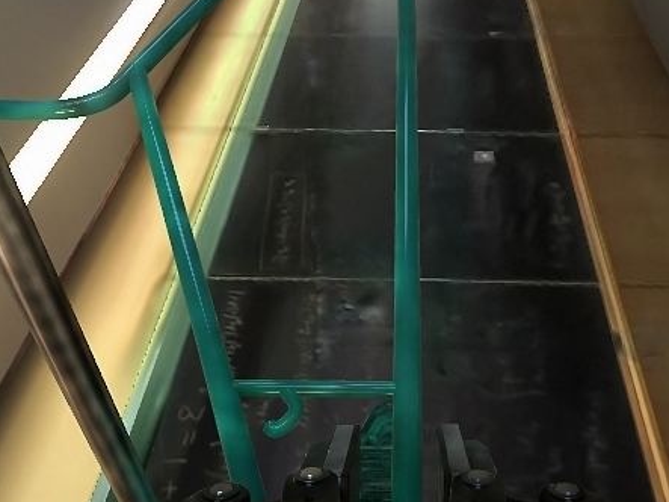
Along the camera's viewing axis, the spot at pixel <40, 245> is thirty-nine centimetres out.
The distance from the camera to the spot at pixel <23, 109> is twenty-nine centimetres.
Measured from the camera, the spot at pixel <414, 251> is twenty-four centimetres away.
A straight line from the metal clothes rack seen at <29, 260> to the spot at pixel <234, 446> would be twenty-three centimetres long.
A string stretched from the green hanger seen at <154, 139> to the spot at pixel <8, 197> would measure twelve centimetres.
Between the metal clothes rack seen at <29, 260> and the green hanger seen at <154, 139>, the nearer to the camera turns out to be the green hanger.
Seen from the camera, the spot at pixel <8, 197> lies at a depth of thirty-six centimetres.
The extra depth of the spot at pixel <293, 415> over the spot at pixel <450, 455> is four centimetres.
